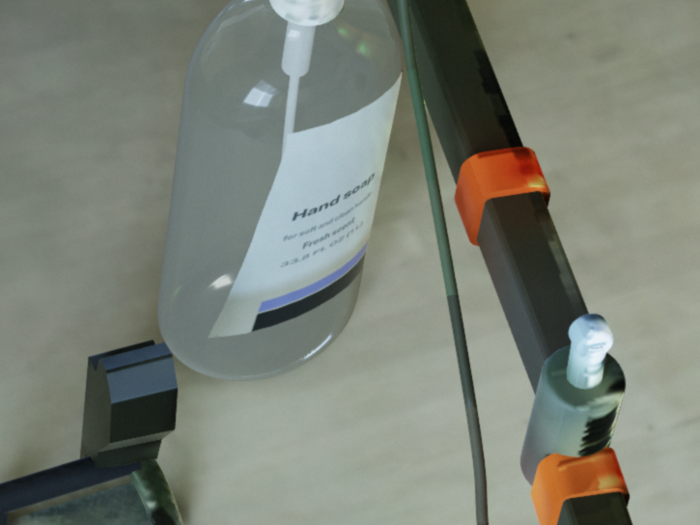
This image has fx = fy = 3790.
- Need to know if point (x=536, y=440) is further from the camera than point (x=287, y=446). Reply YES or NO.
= NO
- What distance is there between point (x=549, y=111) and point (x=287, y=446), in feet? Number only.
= 0.7
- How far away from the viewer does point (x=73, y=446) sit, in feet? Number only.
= 5.1
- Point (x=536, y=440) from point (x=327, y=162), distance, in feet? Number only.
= 1.1
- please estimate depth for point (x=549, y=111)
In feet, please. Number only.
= 5.6
